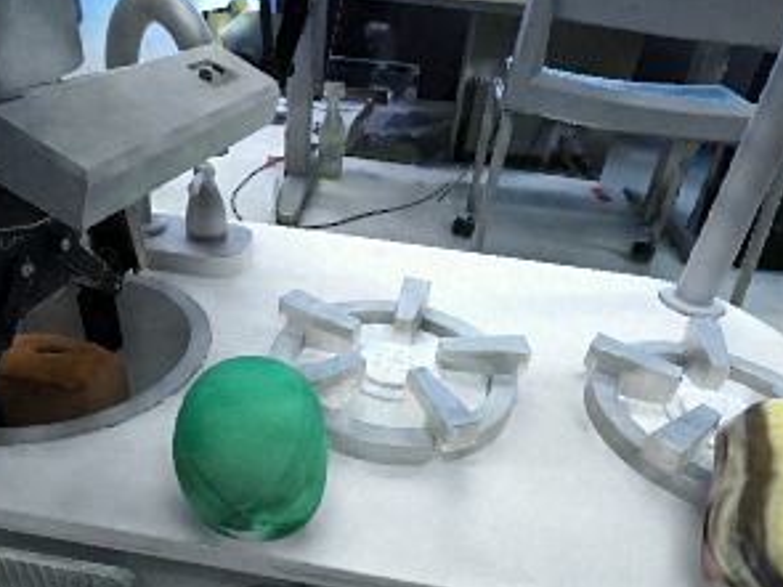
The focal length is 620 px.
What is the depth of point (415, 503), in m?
0.262
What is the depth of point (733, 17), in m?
0.942
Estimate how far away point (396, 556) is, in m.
0.239
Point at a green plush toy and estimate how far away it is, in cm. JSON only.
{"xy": [269, 460], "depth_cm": 21.5}
